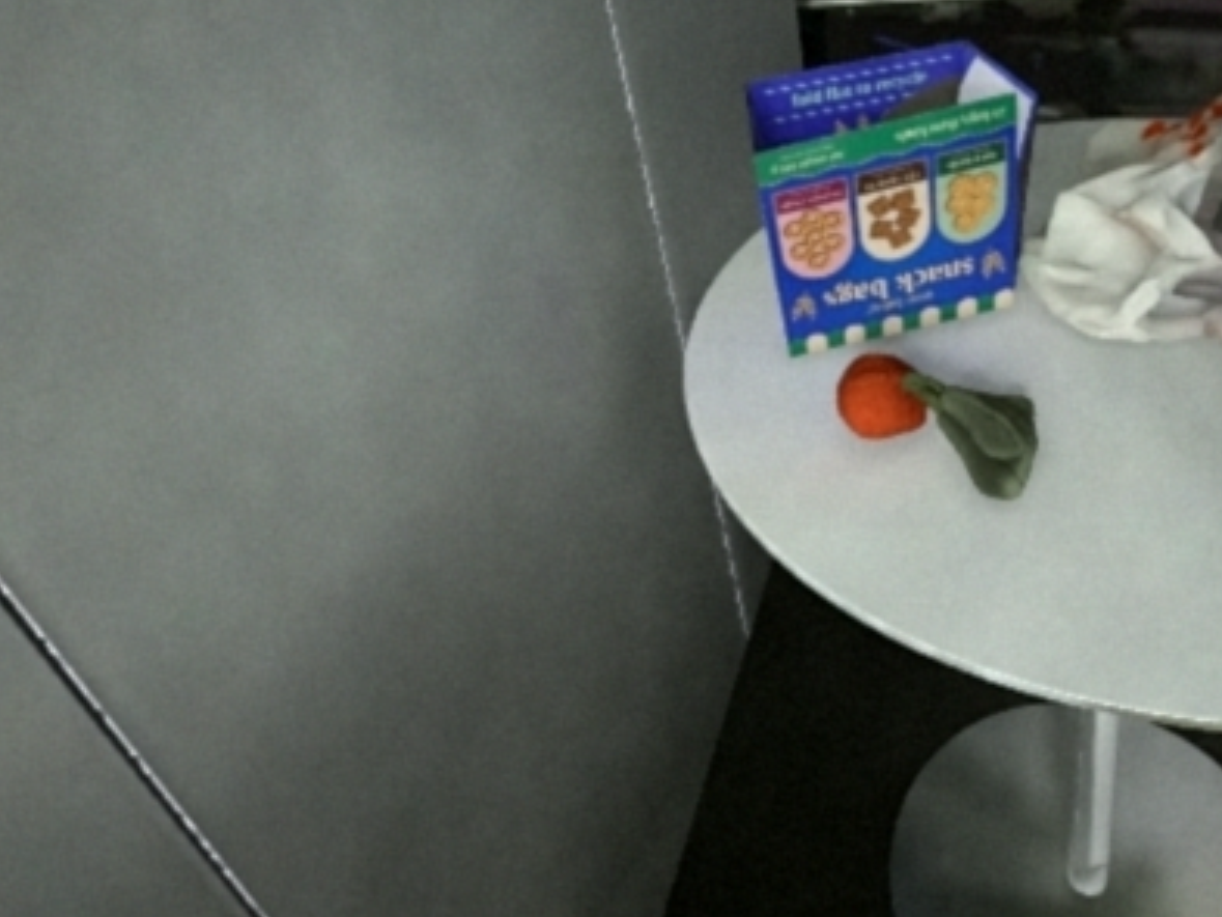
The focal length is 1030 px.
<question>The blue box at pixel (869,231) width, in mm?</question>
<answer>That'd be about 257 millimeters.</answer>
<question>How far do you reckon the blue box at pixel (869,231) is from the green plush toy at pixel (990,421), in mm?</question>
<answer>218 millimeters</answer>
